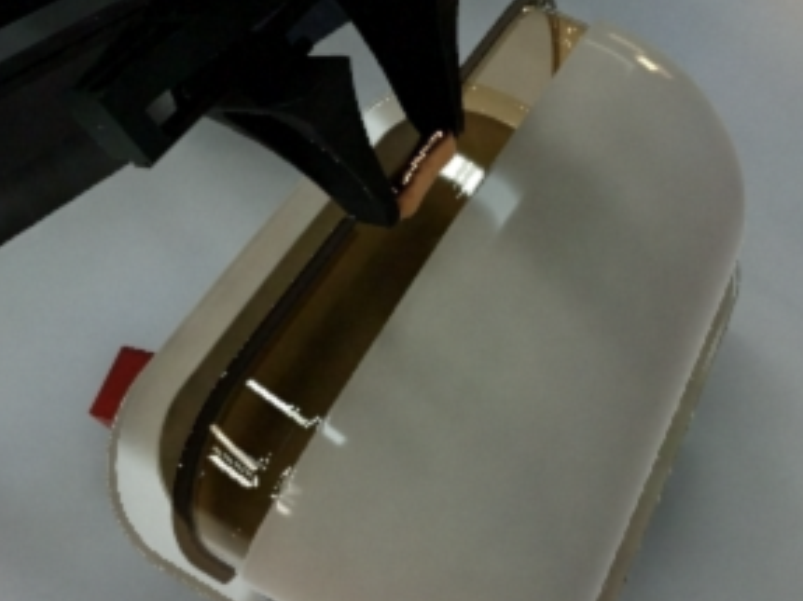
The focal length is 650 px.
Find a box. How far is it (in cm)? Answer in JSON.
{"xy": [423, 373], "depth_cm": 21.4}
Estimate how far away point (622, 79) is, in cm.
27.9
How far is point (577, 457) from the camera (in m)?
0.23
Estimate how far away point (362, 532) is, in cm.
20.0
